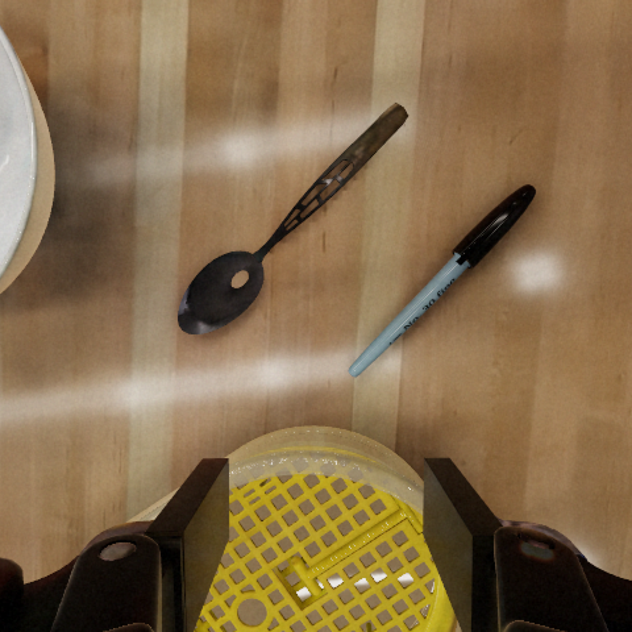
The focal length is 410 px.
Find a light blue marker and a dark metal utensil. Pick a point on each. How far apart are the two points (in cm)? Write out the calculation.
Light blue marker: pixel (410, 312), depth ≈ 22.4 cm
Dark metal utensil: pixel (212, 299), depth ≈ 23.4 cm
Offset in the image plane ≈ 11.2 cm
Depth offset = 23.4 - 22.4 = 1.0 cm
Total distance = √(offset in the image plane² + depth offset²) = √(11.2² + 1.0²) = 11.2 cm
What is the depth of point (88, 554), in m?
0.061
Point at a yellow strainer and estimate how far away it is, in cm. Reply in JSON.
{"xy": [408, 520], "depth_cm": 22.4}
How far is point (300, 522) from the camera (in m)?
0.223
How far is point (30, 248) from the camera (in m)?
0.177
